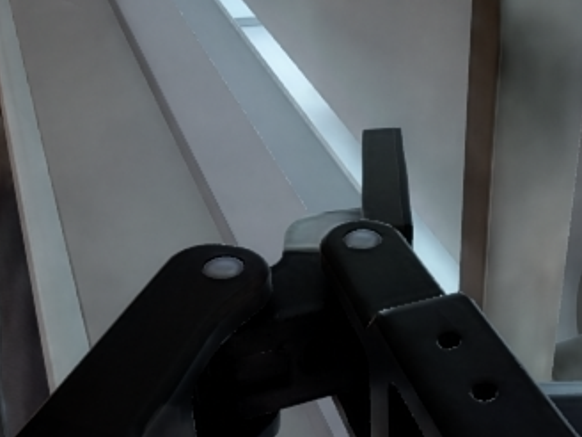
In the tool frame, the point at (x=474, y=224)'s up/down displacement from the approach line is 2.0 centimetres down.
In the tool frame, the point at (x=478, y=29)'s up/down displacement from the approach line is 2.3 centimetres up.
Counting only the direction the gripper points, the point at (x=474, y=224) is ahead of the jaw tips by 1.6 centimetres.
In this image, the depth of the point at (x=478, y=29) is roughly 17.4 centimetres.
